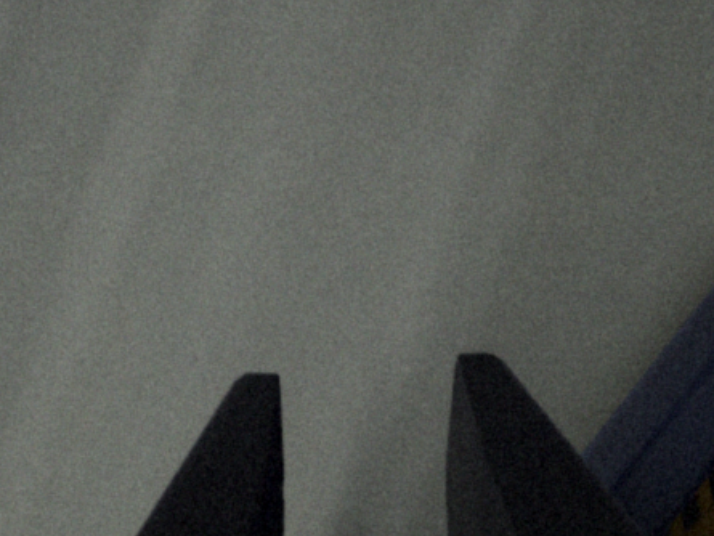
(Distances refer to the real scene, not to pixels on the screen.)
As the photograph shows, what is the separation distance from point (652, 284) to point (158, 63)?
8.6cm

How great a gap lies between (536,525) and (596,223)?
122mm

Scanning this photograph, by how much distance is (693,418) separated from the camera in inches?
4.02

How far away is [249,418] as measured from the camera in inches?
3.02

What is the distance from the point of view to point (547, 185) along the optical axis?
0.18 m

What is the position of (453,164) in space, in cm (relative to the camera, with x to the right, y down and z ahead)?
(1.5, -1.6, 17.7)

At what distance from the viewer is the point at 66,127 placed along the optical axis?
179mm

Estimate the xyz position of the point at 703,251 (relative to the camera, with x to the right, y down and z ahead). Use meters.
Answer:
(0.054, -0.003, 0.175)

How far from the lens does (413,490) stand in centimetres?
17.0

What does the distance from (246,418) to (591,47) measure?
121mm

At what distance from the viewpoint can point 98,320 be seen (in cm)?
17.4

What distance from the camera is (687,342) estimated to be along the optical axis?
14.8cm

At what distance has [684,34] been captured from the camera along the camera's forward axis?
18.0 cm

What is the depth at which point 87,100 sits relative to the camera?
17.9 centimetres

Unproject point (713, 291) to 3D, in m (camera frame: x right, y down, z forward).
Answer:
(0.050, 0.003, 0.160)
